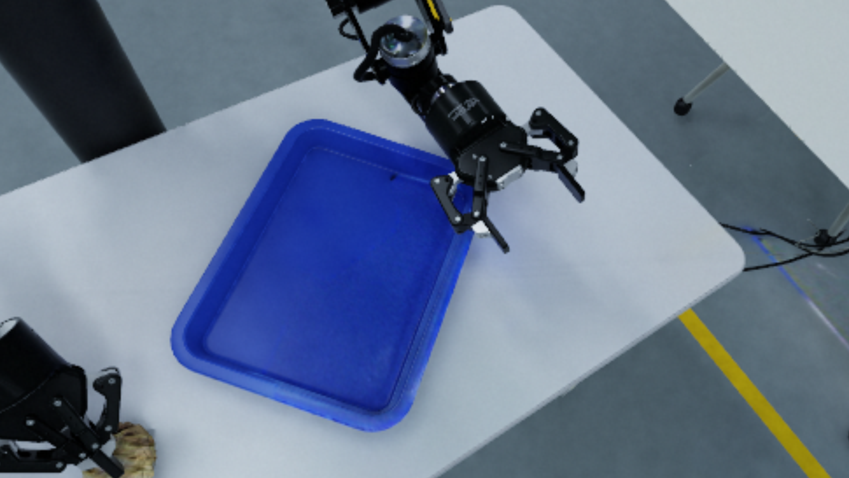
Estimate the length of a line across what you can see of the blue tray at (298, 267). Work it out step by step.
Real span ≈ 29.1 cm
Edge pixels: (227, 232), (446, 311)
Apparent span = √((446 − 227)² + (311 − 232)²) = 233 px
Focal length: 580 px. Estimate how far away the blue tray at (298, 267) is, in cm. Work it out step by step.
Depth = focal length × real span ÷ apparent span = 580 × 29.1 ÷ 233 = 72.4 cm
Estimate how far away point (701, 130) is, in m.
1.906
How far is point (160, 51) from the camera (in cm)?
182.9
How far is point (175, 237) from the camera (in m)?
0.747
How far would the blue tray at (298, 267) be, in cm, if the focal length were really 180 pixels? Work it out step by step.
Depth = focal length × real span ÷ apparent span = 180 × 29.1 ÷ 233 = 22.5 cm
